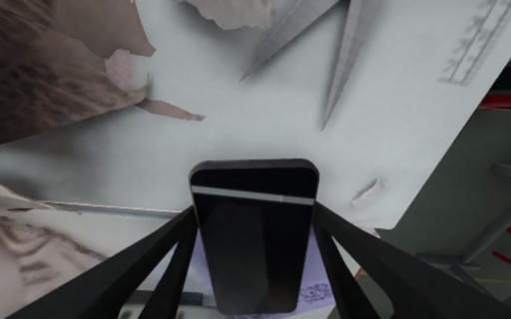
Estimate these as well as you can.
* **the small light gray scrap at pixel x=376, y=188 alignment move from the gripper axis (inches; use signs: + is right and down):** 3.8, -0.1
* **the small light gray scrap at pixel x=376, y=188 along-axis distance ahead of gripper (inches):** 0.7
